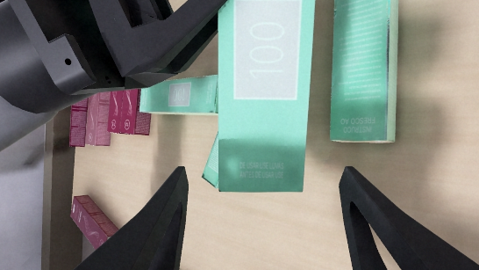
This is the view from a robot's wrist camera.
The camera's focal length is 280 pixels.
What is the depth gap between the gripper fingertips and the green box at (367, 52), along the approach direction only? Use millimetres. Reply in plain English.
Something like 143 mm.
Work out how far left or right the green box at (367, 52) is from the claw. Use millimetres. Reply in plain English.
Roughly 93 mm to the right.
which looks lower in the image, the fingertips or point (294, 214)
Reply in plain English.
Point (294, 214) is lower in the image.
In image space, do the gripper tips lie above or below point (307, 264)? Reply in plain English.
The gripper tips appear above point (307, 264) in the picture.
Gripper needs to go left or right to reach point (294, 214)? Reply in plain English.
From what I can see, right.
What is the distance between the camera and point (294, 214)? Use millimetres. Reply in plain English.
It's roughly 310 mm from the lens.
